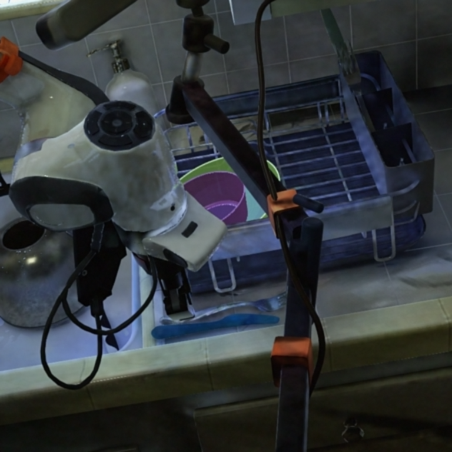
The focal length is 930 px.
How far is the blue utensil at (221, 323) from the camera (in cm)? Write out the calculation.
Physical size: about 16.7 cm
Opposite edges: (150, 333), (273, 316)
Size in pixels = sqrt((273 - 150)^2 + (333 - 316)^2) = 124 px
Depth = focal length * physical size / size in pixels = 930 * 16.7 / 124 = 125.2 cm
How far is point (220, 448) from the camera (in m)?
1.295
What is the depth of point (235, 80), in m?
1.581
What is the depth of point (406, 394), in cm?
126.3
